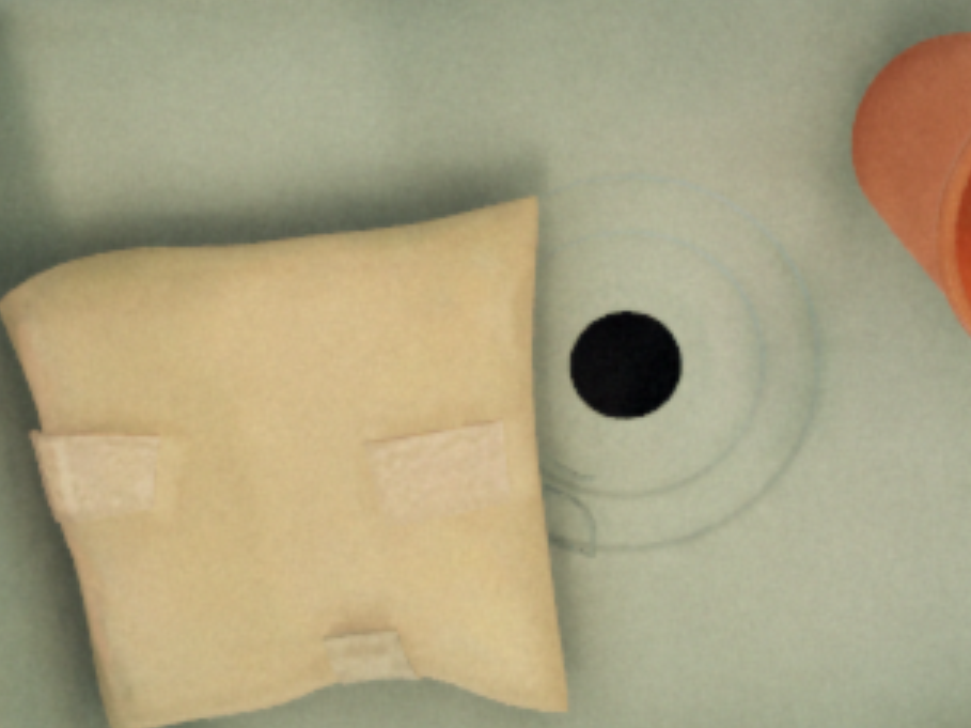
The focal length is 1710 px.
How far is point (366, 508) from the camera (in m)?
0.248
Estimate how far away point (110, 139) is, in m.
0.248
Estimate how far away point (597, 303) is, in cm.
26.4
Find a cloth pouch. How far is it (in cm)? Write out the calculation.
Location: (318, 514)
Edges: (44, 484), (537, 454)
Span in the image = √((537 - 44)² + (484 - 454)²) = 494 px
Physical span ≈ 7.2 cm
Depth = focal length × physical span / span in the image = 1710 × 7.2 / 494 = 24.9 cm
